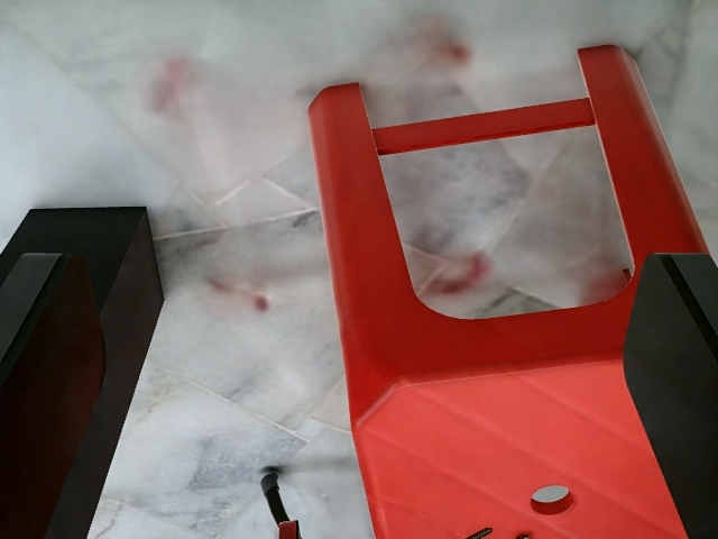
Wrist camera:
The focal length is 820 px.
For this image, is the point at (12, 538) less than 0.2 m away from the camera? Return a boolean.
True
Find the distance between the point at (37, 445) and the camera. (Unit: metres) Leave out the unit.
0.093
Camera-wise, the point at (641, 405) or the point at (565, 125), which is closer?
point at (641, 405)
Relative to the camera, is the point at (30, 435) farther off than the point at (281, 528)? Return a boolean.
False
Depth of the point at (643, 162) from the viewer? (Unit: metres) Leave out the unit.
0.701
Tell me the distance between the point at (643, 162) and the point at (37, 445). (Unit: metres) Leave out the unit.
0.679
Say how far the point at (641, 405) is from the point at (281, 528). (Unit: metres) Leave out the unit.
0.864
